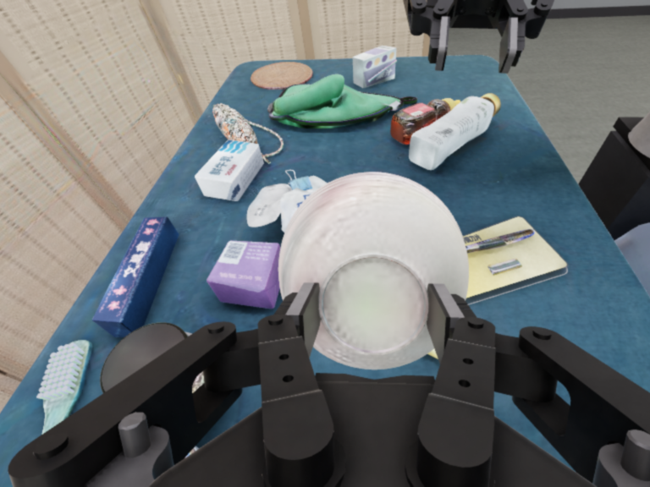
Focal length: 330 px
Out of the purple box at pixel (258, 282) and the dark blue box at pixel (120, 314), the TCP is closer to the purple box.
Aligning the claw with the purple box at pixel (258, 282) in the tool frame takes 12.5 cm left and 6.5 cm down.
